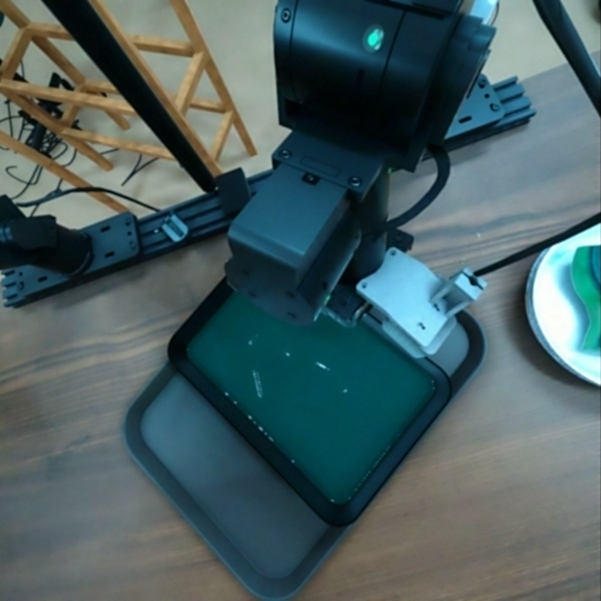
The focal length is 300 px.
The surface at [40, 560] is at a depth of 41.0 cm.
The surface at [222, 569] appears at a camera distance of 37.1 cm.
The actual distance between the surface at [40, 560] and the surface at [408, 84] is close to 65.3 cm.
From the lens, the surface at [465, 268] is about 22.0 cm away.
